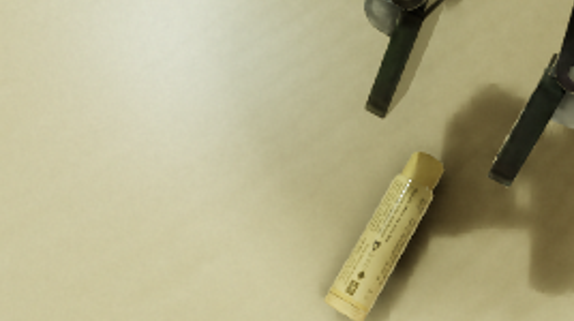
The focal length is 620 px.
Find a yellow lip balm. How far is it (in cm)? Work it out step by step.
Pixel: (393, 215)
Edges: (342, 312), (433, 156)
Size in the image = sqrt((433 - 342)^2 + (312 - 156)^2) = 181 px
Actual size ≈ 6.4 cm
Depth = focal length * actual size / size in the image = 620 * 6.4 / 181 = 21.9 cm
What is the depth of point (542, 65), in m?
0.252
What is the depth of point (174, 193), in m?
0.241
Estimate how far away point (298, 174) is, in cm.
24.2
